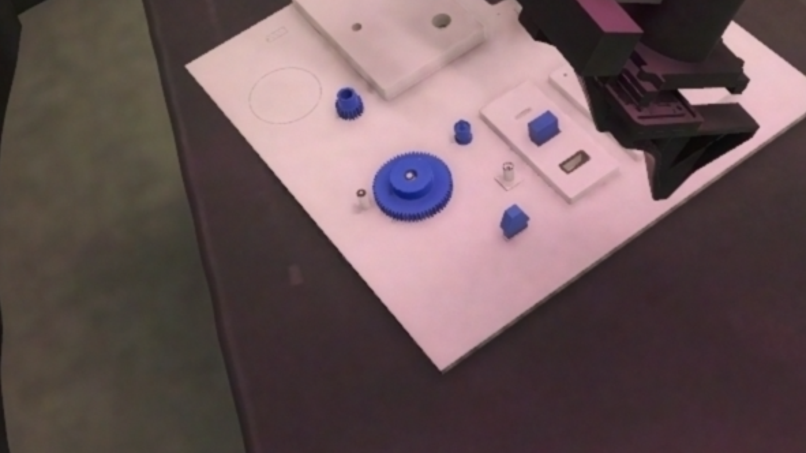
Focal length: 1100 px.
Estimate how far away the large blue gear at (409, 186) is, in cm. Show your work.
Real span ≈ 6.3 cm
Edge pixels: (372, 186), (452, 186)
Span in the image = 452 − 372 = 80 px
Distance = focal length × real span / span in the image = 1100 × 6.3 / 80 = 86.6 cm
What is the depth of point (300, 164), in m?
0.887
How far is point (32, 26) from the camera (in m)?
2.103
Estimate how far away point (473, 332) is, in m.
0.788
